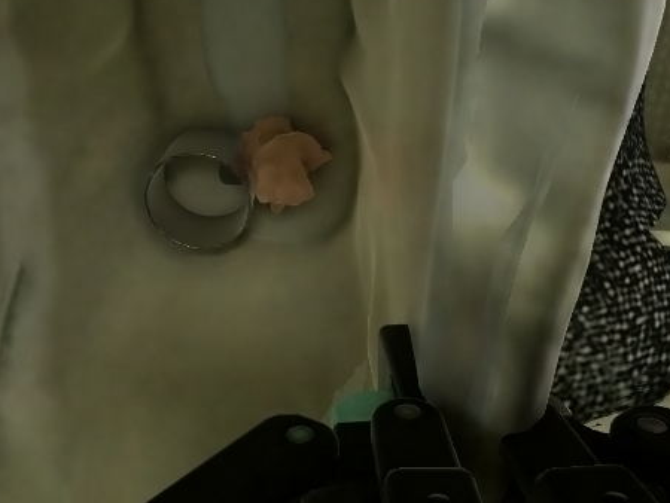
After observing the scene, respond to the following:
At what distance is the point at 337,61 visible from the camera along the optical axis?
14.71 inches

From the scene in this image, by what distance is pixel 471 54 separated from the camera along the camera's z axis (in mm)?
105

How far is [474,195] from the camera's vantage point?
112mm

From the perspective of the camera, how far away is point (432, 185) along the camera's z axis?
13.2cm

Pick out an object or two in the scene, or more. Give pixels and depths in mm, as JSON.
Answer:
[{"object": "crumpled paper", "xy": [297, 154], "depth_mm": 373}, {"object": "hollow cylinder", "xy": [160, 206], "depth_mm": 396}]

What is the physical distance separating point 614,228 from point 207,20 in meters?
0.359

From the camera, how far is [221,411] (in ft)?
1.014

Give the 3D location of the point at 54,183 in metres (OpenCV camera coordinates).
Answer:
(-0.107, -0.026, 0.285)

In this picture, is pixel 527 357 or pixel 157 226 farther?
pixel 157 226

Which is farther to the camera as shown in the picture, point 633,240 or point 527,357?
point 633,240

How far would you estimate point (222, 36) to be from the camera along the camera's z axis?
1.252ft

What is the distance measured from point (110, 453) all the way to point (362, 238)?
138mm

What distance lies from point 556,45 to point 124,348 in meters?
0.265

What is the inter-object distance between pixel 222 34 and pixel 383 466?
311 millimetres

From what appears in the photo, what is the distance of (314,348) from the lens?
0.338 meters

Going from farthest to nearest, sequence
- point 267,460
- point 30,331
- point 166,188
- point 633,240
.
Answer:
1. point 633,240
2. point 166,188
3. point 30,331
4. point 267,460

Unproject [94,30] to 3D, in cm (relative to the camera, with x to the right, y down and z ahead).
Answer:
(-10.2, -9.4, 31.9)

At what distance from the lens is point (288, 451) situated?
114 millimetres
